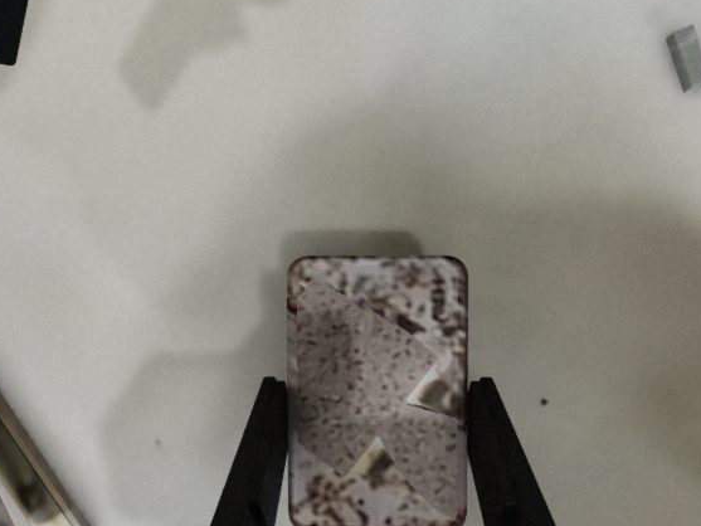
Input: depth from camera for the spot at (x=81, y=321)
[centimetres]
Output: 17.6 cm
Input: Tell me the distance between the spot at (x=81, y=321) and the spot at (x=125, y=145). [centimetres]
Output: 8.2 cm
Input: What's the z-distance of the spot at (x=342, y=203) from the camera (centimetres)?
Output: 18.1 cm
Input: The spot at (x=531, y=363) — depth (centimetres)?
Output: 16.7 cm
Input: Distance of the spot at (x=125, y=145) from the lens (centimetres)?
Output: 18.7 cm
Input: What's the camera's distance to the spot at (x=32, y=466) (centimetres)?
Output: 16.1 cm
